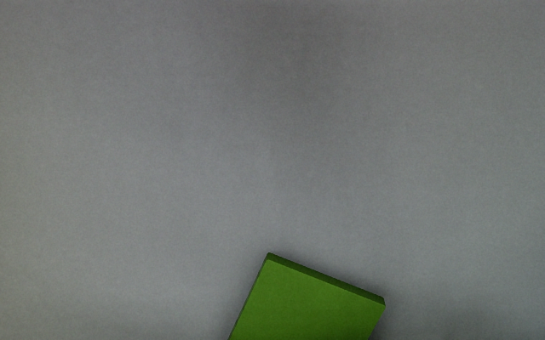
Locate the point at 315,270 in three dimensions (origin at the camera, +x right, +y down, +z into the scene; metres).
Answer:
(0.008, 0.019, 0.104)

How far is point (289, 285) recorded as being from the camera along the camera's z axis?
102 millimetres

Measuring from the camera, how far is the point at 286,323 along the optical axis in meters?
0.105

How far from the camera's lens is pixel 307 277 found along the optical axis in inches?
4.00

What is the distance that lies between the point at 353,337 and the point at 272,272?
21mm

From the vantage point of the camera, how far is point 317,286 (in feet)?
0.335

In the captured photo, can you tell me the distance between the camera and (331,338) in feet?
0.346

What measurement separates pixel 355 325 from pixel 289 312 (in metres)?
0.013

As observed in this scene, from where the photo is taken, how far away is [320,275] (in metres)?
0.103

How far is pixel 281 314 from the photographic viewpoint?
0.105 metres

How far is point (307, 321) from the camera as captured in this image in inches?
4.12

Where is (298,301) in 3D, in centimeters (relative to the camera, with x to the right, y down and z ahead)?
(0.5, 2.5, 10.3)

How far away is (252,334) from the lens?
0.106 meters

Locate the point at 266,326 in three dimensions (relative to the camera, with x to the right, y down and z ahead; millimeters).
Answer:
(-1, 31, 106)

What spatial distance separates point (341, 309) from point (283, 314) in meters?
0.011
